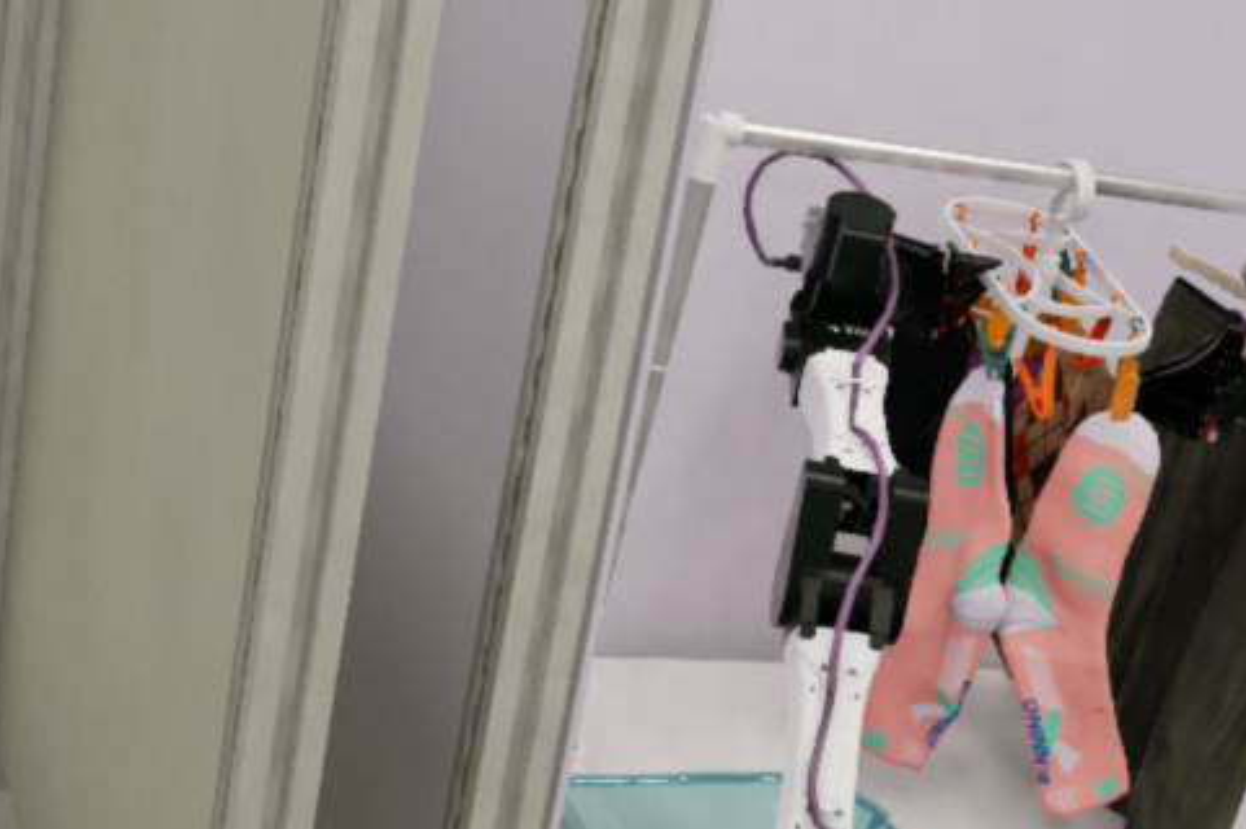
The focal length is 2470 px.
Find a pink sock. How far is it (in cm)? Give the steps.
Position in the image: (972, 488)
Opposite edges: (904, 766), (1002, 411)
Span in pixels = sqrt((1002 - 904)^2 + (766 - 411)^2) = 368 px
Actual span: about 34.1 cm
Distance from the camera = focal length * actual span / span in pixels = 2470 * 34.1 / 368 = 228.9 cm
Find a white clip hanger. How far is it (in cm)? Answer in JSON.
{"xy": [1001, 332], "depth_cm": 211.3}
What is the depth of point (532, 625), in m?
1.230
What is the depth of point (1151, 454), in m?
2.090
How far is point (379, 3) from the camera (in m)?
1.021
